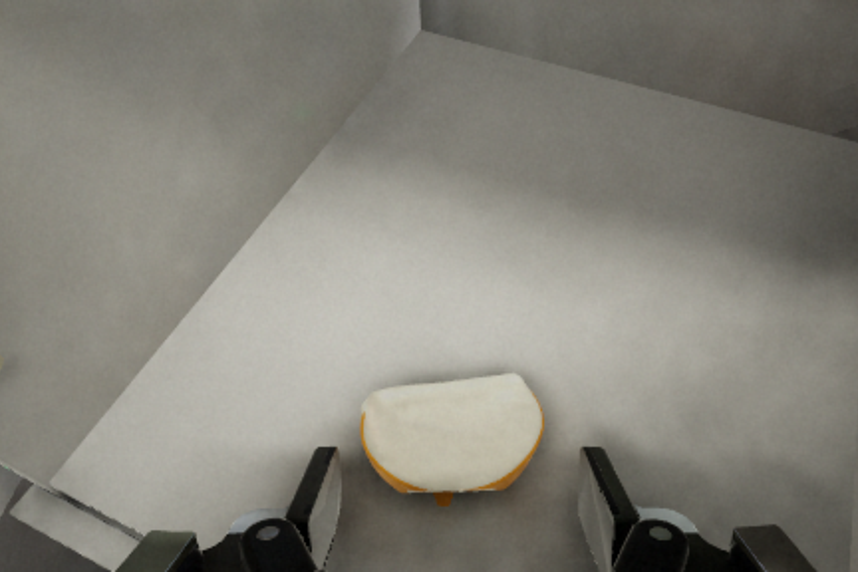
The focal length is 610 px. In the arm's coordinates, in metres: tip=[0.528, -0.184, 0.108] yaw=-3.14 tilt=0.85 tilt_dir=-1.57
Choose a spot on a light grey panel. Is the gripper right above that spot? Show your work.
Light grey panel: at (60, 521)
Spot straight below the gripper: (459, 480)
Gap right in the picture ≈ -0.128 m
Gap up in the picture ≈ -0.012 m
Picture right, in the arm's axes = (cos(yaw), sin(yaw)) = (cos(-3.14), sin(-3.14)) = (-1.000, -0.002)
Picture up, in the arm's axes = (-sin(yaw), cos(yaw)) = (0.002, -1.000)
Move = gap right × picture right + gap up × picture up = -0.128 × (-1.000, -0.002) + (-0.012) × (0.002, -1.000) = (0.128, 0.012) m
New position = tip + move = (0.528, -0.184) + (0.128, 0.012) = (0.656, -0.172) m
Length of the move = √(0.128² + 0.012²) = 0.129 m
Lined up (within 0.02 m)? 0.129 ≥ 0.02, so no
